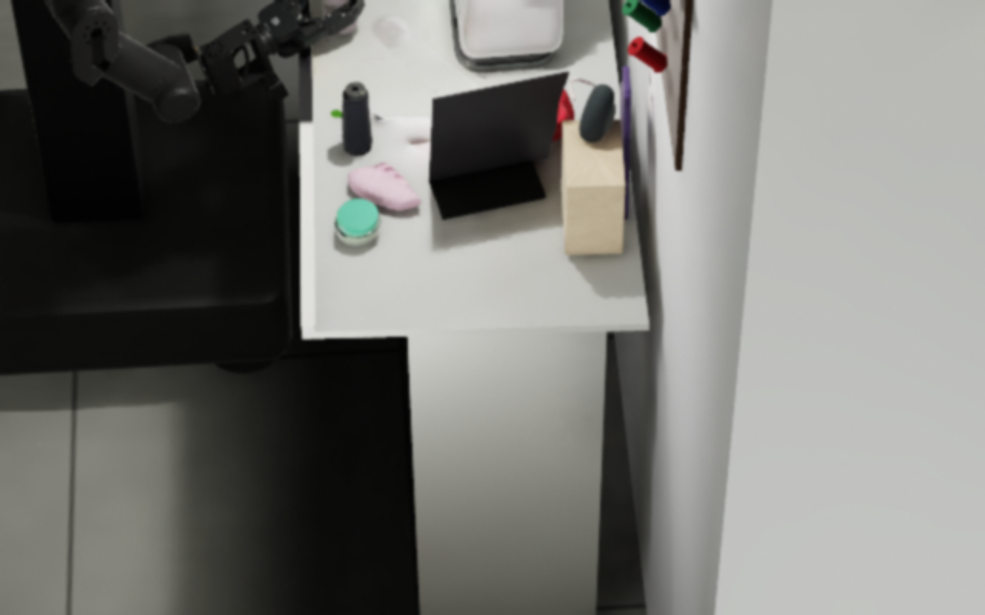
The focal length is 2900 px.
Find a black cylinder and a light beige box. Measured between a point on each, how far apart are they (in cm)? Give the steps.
Black cylinder: at (354, 106), depth ≈ 448.9 cm
Light beige box: at (594, 194), depth ≈ 433.4 cm
Offset across the image ≈ 39.3 cm
Depth offset = 448.9 − 433.4 = 15.5 cm
Distance = √(offset across the image² + depth offset²) = √(39.3² + 15.5²) = 42.2 cm
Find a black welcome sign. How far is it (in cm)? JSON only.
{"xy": [470, 172], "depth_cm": 454.2}
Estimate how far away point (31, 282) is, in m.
5.10
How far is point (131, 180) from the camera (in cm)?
511.5
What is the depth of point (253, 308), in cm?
507.9
